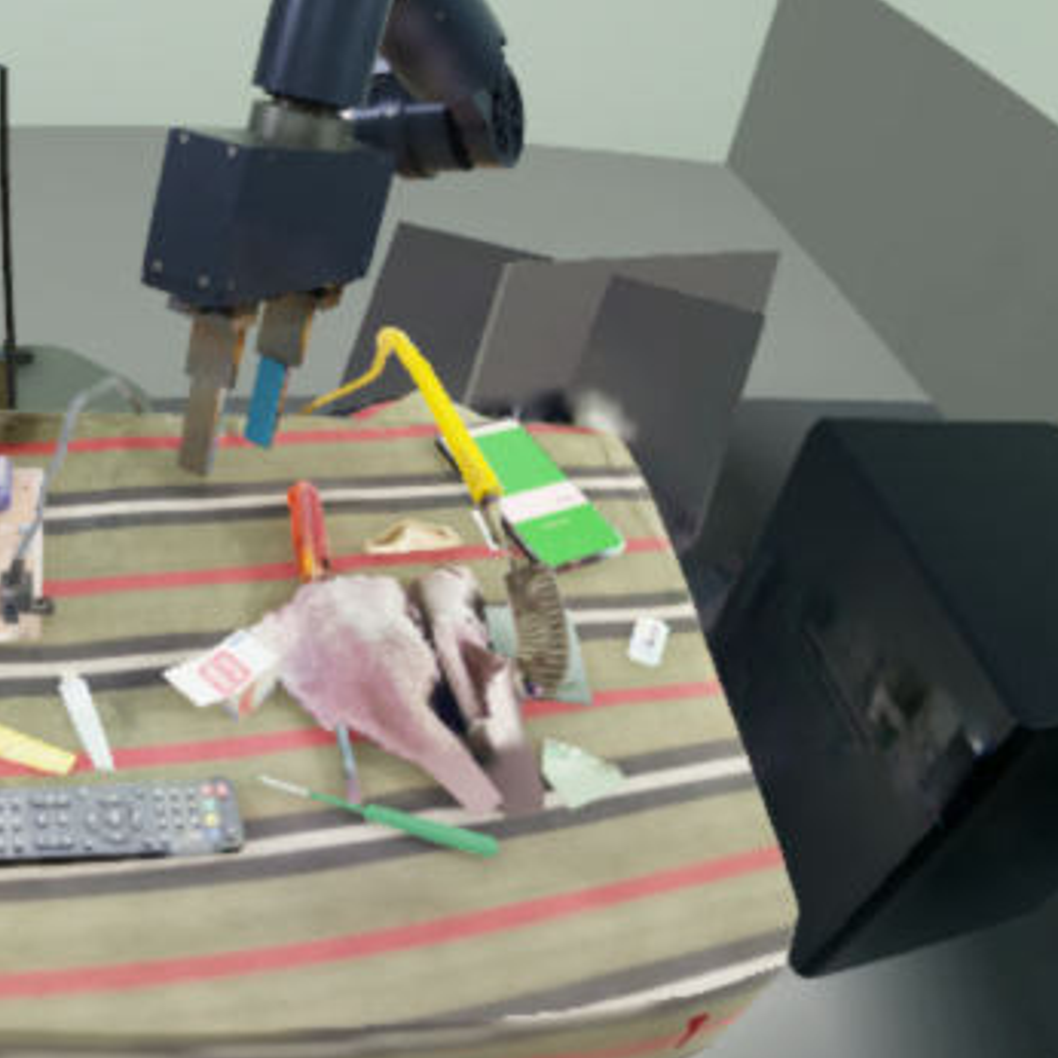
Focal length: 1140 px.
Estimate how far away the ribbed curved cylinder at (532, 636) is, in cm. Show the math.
Actual size ~ 8.2 cm
Endpoints: (513, 569), (550, 699)
Size in the image = sqrt((550 - 513)**2 + (699 - 569)**2) = 135 px
Depth = focal length * actual size / size in the image = 1140 * 8.2 / 135 = 69.2 cm
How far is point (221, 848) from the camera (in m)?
0.58
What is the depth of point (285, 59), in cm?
49.7
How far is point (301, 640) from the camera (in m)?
0.70
